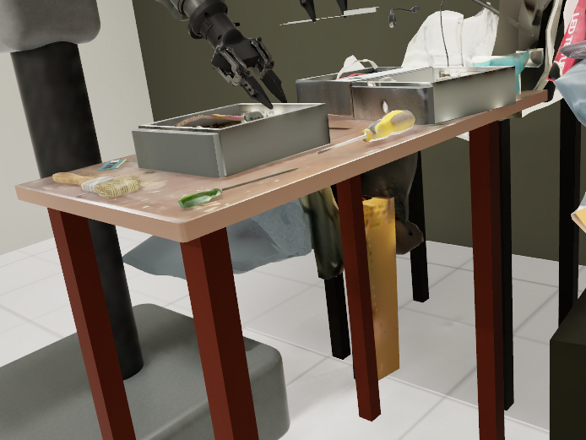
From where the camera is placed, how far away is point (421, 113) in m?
0.978

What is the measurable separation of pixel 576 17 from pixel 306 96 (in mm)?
505

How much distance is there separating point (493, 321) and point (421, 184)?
34.55 inches

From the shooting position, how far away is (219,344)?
75.3 cm

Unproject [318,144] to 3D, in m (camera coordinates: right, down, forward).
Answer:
(0.037, -0.108, 0.910)

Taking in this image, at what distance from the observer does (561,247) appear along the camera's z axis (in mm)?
1806

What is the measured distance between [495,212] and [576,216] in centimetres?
22.6

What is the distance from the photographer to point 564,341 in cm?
106.9

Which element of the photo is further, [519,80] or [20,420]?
[20,420]

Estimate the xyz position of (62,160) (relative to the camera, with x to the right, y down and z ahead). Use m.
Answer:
(-0.463, -0.118, 1.262)

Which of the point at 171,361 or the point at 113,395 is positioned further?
the point at 171,361

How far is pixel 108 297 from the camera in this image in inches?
53.66

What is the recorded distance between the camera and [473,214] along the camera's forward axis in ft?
4.083

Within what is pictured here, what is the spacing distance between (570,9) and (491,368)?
0.714 metres

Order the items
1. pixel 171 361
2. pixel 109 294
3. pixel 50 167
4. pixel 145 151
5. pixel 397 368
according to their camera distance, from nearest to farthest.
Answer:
pixel 145 151, pixel 50 167, pixel 109 294, pixel 171 361, pixel 397 368

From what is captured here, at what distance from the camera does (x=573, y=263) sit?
179.7cm

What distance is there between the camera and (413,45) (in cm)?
144.1
